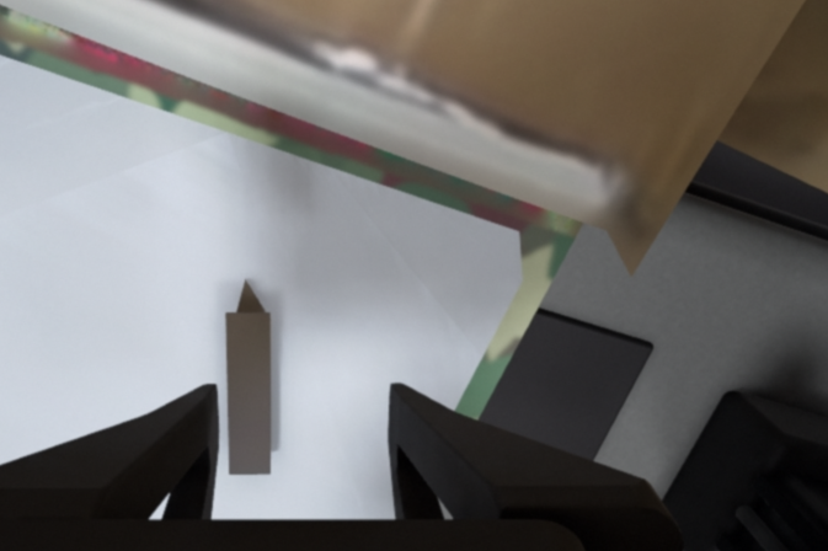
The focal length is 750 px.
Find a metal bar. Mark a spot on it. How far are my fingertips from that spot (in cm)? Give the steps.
Where the fingertips would meet: at (303, 410), depth: about 15.9 cm
Metal bar: at (247, 383), depth: about 20.7 cm
Forward = object depth - fingertip depth = 20.7 - 15.9 = 4.8 cm
Right of the fingertips: about -1.6 cm
Down from the fingertips: about 0.4 cm
Distance = sqrt(forward^2 + right^2 + down^2) = sqrt(4.8^2 + (-1.6)^2 + 0.4^2) = 5.1 cm
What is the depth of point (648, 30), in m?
0.185
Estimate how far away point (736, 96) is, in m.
0.192
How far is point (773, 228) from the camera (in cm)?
71.0
